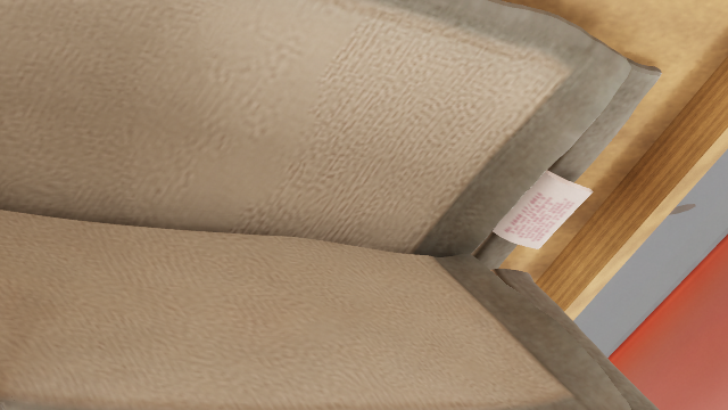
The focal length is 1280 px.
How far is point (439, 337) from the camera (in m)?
0.34
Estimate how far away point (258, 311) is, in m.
0.30
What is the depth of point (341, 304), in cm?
32.2
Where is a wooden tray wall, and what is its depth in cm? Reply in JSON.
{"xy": [671, 158], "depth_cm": 40.2}
